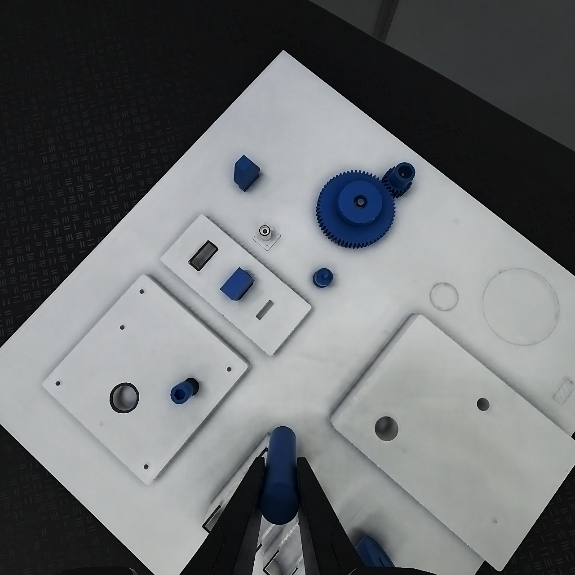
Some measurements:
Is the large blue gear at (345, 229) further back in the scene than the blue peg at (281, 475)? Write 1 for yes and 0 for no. 1
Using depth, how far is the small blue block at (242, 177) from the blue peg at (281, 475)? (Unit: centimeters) 18.4 cm
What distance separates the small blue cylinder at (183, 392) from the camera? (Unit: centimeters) 16.6 cm
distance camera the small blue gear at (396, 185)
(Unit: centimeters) 18.9 cm
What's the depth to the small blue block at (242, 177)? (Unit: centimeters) 18.3 cm
